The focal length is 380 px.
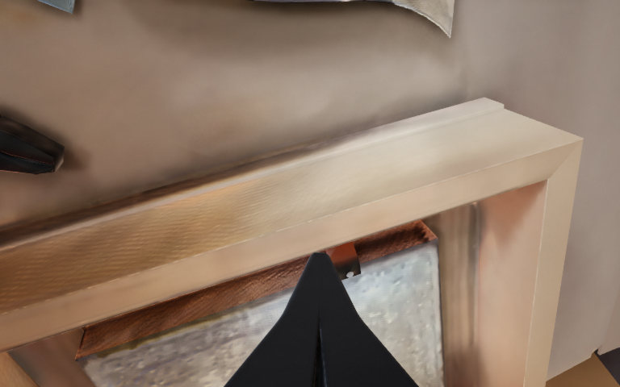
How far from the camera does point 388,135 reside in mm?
206

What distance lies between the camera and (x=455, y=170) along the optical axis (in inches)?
6.49

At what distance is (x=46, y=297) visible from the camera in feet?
0.465

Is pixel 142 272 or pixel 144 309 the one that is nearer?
pixel 142 272

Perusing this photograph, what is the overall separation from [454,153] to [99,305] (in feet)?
0.541

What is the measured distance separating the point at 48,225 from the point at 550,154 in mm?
242

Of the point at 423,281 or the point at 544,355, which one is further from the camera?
the point at 544,355

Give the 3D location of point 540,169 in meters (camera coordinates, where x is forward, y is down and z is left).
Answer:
(0.170, -0.011, -0.103)

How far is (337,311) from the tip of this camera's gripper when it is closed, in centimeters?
3.6

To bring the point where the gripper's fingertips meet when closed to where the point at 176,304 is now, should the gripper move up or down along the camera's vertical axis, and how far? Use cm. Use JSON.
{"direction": "down", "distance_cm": 3.9}

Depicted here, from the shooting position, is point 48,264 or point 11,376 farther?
point 11,376

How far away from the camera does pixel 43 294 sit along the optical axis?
144 mm

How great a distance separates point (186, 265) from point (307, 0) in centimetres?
12.4

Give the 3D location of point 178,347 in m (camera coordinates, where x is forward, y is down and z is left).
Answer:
(0.200, 0.081, 0.069)

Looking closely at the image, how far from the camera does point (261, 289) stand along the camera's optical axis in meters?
0.205

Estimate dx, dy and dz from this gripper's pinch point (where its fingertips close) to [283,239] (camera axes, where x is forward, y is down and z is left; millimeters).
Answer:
(43, -3, 14)

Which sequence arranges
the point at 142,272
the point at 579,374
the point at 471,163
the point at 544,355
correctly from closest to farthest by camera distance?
the point at 142,272
the point at 471,163
the point at 544,355
the point at 579,374

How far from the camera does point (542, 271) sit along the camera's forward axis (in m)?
0.203

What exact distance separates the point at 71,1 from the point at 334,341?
17.3 cm

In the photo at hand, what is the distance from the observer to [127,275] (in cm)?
14.4

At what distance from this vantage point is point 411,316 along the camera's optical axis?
232mm

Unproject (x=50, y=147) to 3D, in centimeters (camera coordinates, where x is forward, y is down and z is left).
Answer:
(17.3, -2.1, 11.9)

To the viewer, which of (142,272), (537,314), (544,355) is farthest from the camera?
(544,355)

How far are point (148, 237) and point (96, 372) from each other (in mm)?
88

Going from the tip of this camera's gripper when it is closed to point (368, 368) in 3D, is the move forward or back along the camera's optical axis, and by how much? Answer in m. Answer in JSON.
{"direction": "back", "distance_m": 0.052}

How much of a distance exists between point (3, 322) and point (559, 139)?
9.39 inches

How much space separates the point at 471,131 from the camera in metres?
0.196
